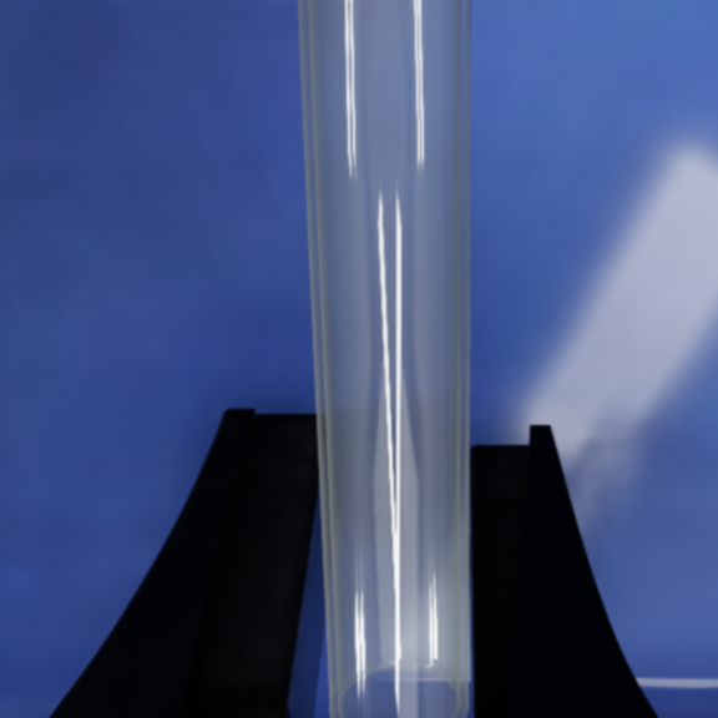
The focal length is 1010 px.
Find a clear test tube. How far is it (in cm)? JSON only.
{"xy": [399, 166], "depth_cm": 10.6}
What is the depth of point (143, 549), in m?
0.160
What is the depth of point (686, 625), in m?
0.166
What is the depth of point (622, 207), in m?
0.144
